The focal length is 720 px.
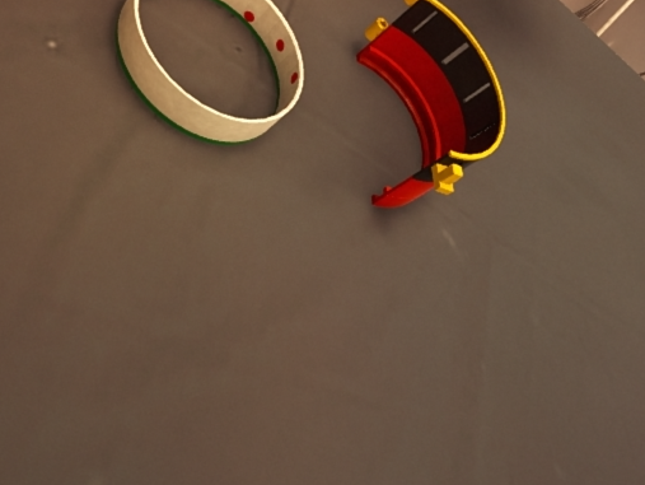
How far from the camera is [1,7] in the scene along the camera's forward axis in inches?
16.63

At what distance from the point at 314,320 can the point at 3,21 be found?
0.26 metres

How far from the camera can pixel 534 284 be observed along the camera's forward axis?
64.7 cm

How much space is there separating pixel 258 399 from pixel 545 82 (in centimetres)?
55.0

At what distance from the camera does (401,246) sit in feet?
1.83

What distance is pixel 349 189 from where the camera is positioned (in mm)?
546

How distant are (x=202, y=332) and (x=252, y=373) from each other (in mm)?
40

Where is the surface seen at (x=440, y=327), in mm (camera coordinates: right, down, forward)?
(91, 65, 549)

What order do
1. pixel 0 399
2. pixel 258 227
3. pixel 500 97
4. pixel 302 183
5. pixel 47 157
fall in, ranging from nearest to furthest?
pixel 0 399 < pixel 47 157 < pixel 258 227 < pixel 302 183 < pixel 500 97

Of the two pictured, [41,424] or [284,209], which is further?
[284,209]

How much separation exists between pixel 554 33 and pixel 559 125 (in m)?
0.15

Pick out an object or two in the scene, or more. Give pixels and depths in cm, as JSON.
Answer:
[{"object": "curved wall", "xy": [421, 96], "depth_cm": 61.8}, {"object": "white ring band", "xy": [255, 13], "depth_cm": 53.1}]

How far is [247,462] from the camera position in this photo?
0.41m

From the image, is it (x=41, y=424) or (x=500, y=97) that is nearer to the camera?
(x=41, y=424)

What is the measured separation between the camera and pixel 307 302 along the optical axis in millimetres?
479

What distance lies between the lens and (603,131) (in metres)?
0.85

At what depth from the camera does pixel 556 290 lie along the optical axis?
0.66m

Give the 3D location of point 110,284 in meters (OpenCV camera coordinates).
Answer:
(-0.118, 0.023, 0.398)
